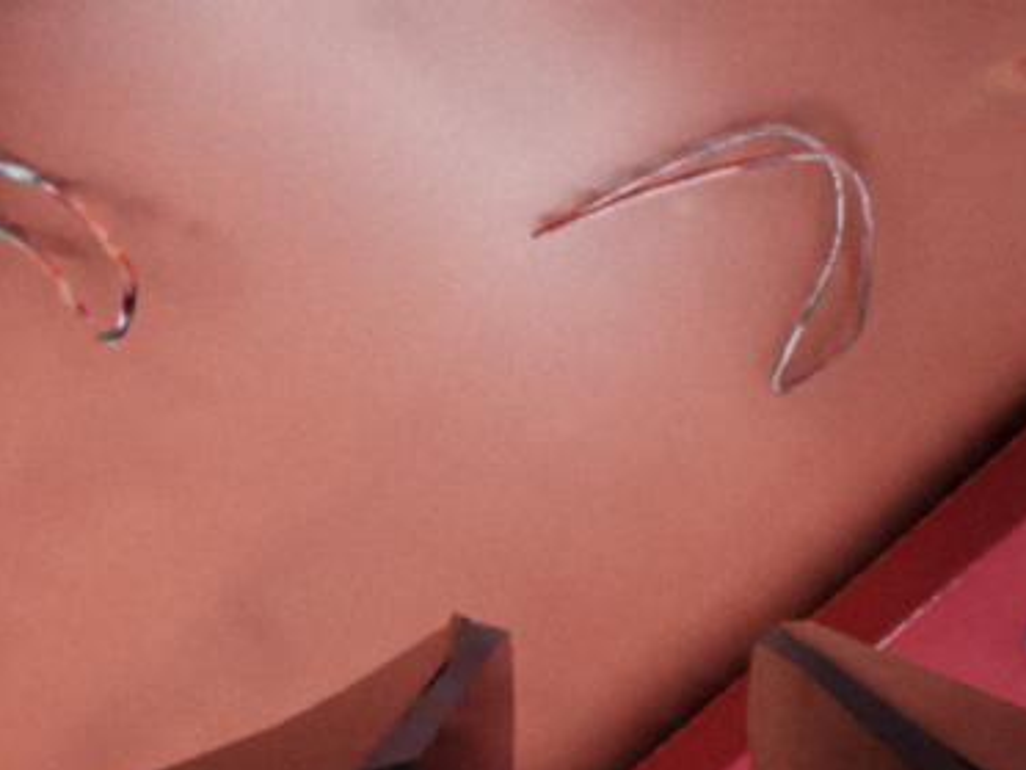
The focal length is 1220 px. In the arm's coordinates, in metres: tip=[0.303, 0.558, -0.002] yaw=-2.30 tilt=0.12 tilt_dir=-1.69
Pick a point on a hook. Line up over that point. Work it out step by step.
Hook: pixel (599, 205)
Where the gripper would land: (541, 178)
Error right in the picture ≈ 0.008 m
Error up in the picture ≈ -0.003 m
Picture right, in the arm's axes = (cos(yaw), sin(yaw)) = (cos(-2.30), sin(-2.30)) = (-0.666, -0.746)
Picture up, in the arm's axes = (-sin(yaw), cos(yaw)) = (0.746, -0.666)
Move = error right * picture right + error up * picture up = 0.008 * (-0.666, -0.746) + (-0.003) * (0.746, -0.666) = (-0.008, -0.004) m
New position = tip + move = (0.303, 0.558) + (-0.008, -0.004) = (0.295, 0.554) m
Distance to move = sqrt((-0.008)^2 + (-0.004)^2) = 0.009 m
Lined up before moving (within 0.02 m)? 0.009 < 0.02, so yes
